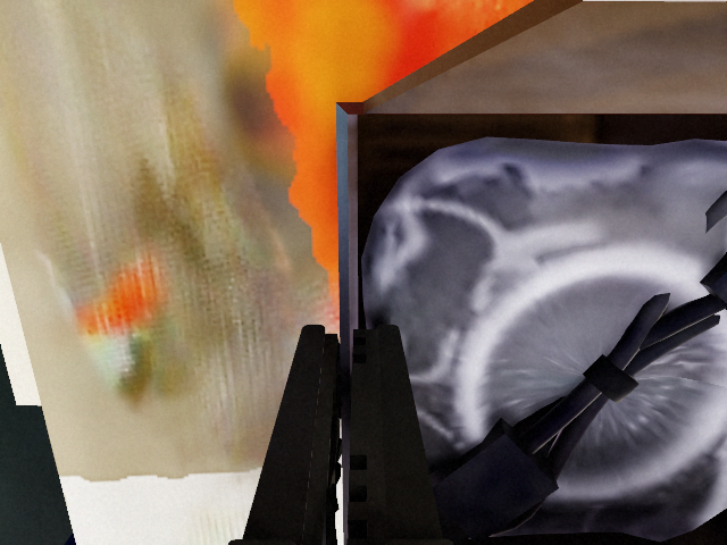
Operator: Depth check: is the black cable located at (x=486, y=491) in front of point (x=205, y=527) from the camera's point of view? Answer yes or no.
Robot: Yes
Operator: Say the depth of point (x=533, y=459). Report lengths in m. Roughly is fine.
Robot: Maybe 0.09 metres.
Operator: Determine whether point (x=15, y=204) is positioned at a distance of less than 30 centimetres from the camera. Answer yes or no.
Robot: Yes
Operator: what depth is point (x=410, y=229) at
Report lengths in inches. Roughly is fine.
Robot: Roughly 3 inches.
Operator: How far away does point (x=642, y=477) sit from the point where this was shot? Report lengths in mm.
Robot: 92 millimetres from the camera.
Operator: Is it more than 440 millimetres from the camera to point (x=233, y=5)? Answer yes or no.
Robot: No
